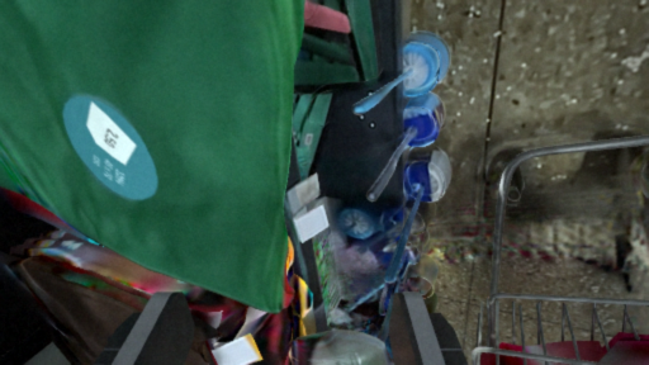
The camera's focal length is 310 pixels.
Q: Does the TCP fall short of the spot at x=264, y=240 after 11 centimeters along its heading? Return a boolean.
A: False
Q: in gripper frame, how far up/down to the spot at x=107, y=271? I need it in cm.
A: down: 13
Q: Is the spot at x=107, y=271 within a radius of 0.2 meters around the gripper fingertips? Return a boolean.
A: False
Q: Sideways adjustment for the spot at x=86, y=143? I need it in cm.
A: left: 14
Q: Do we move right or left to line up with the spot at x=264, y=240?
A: left
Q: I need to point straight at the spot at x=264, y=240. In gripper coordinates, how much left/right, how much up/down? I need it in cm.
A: left: 3, then down: 4
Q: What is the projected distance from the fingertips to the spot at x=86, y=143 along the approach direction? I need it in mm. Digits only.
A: 125
